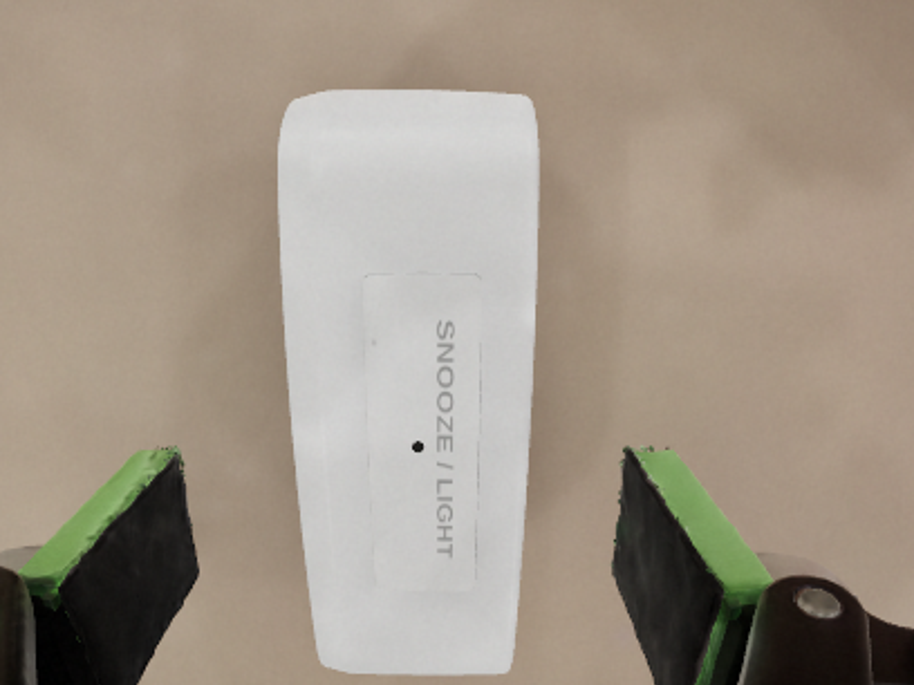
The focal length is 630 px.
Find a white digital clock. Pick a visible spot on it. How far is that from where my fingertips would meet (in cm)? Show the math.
Where the fingertips would meet: at (404, 493), depth ≈ 10.5 cm
White digital clock: at (357, 236), depth ≈ 10.7 cm
Forward = object depth - fingertip depth = 10.7 - 10.5 = 0.2 cm
Right of the fingertips ≈ -0.8 cm
Down from the fingertips ≈ -4.5 cm
Straight-line distance = √(forward² + right² + down²) = √(0.2² + (-0.8)² + (-4.5)²) = 4.6 cm
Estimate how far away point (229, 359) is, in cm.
18.6
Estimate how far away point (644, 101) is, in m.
0.157
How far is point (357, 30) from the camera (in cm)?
15.0
